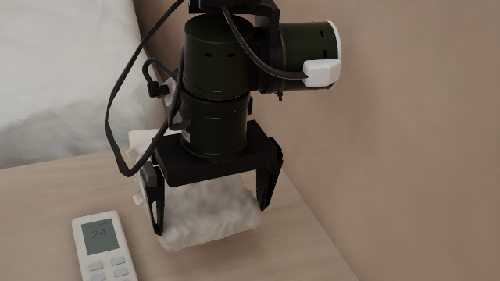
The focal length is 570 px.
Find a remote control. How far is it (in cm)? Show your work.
Pixel: (103, 236)
Edges: (78, 255), (127, 245)
Size in the image = sqrt((127 - 78)^2 + (255 - 245)^2) = 50 px
True size: about 5.0 cm
Depth = focal length * true size / size in the image = 570 * 5.0 / 50 = 57.0 cm
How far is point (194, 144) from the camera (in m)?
0.48
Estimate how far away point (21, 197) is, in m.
0.68
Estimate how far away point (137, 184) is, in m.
0.60
